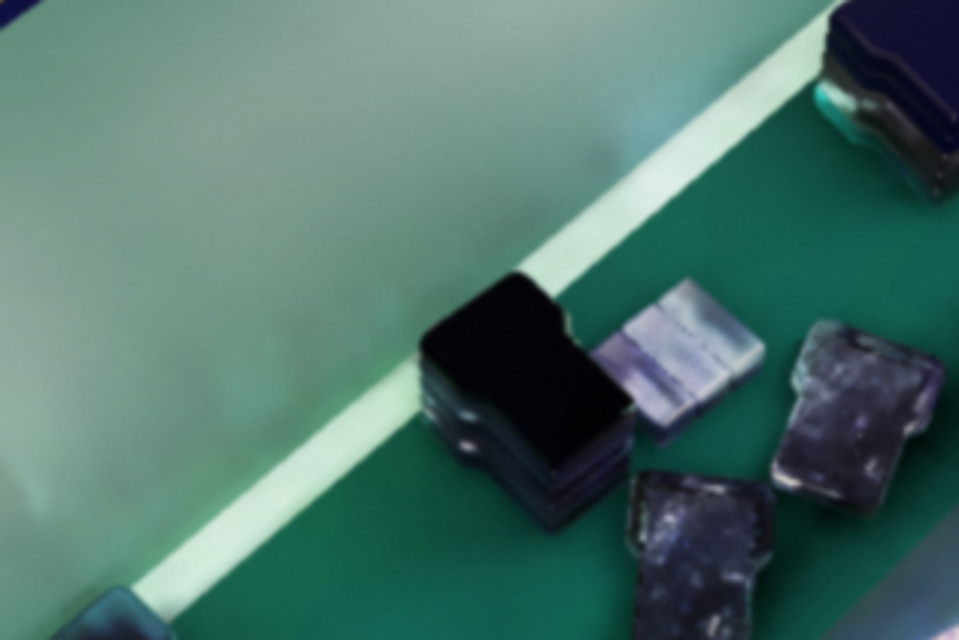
The real-world width of the dark board at 857,368 is close to 0.08 meters.
